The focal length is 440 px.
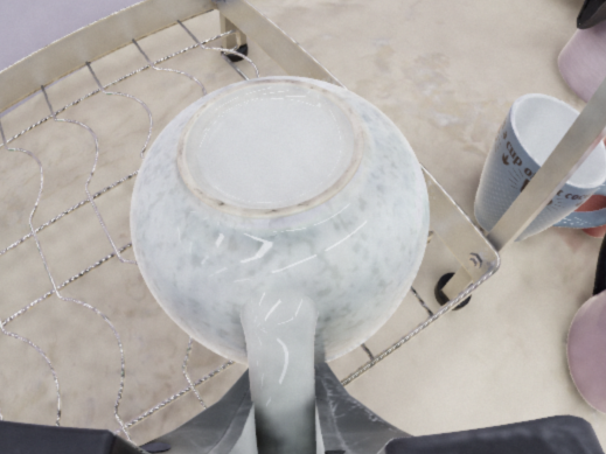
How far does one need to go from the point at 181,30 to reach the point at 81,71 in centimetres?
10.0

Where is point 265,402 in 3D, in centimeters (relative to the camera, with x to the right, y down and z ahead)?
(-0.9, 4.3, 10.2)

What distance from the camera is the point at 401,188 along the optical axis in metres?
0.117

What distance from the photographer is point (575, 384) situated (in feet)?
0.770

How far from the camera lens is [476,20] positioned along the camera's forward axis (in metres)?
0.422

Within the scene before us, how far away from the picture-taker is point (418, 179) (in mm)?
126

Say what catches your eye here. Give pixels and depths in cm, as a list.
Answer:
- speckled white cup [270,219]: 10.4 cm

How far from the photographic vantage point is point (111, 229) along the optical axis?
10.84 inches

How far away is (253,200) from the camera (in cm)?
11.0

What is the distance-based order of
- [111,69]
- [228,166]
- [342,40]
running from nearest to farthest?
[228,166] → [111,69] → [342,40]

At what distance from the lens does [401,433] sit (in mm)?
74

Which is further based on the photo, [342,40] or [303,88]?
[342,40]

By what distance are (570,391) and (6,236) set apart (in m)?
0.401

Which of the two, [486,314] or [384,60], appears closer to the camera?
[486,314]

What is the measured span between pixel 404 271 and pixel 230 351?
0.054 meters

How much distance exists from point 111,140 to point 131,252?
100 millimetres

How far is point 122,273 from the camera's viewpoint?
26.1 cm

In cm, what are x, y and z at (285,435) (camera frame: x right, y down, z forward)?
(-0.4, 5.2, 10.2)
